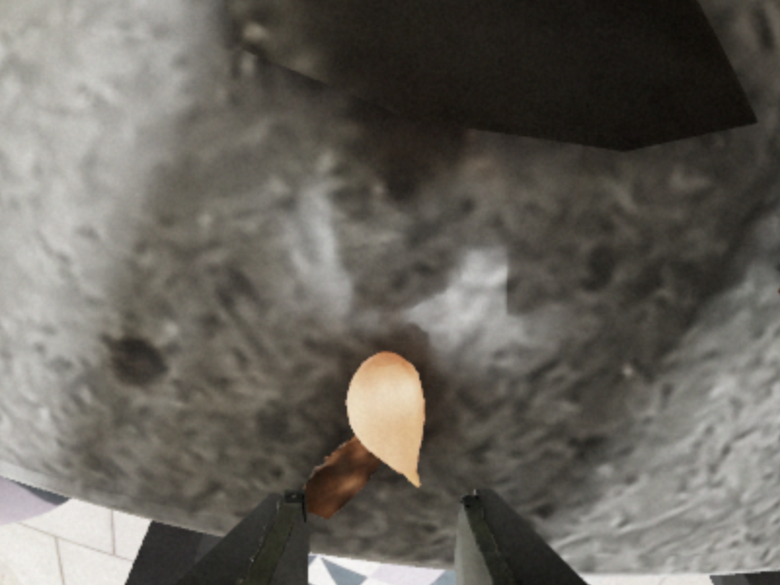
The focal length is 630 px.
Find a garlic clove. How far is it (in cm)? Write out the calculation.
Pixel: (379, 402)
Edge pixels: (349, 420), (424, 420)
Size in the image = 424 − 349 = 75 px
Actual size ≈ 1.4 cm
Distance from the camera = focal length × actual size / size in the image = 630 × 1.4 / 75 = 11.8 cm
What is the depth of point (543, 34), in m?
0.094
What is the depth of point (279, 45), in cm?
9.5
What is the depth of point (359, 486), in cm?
12.6
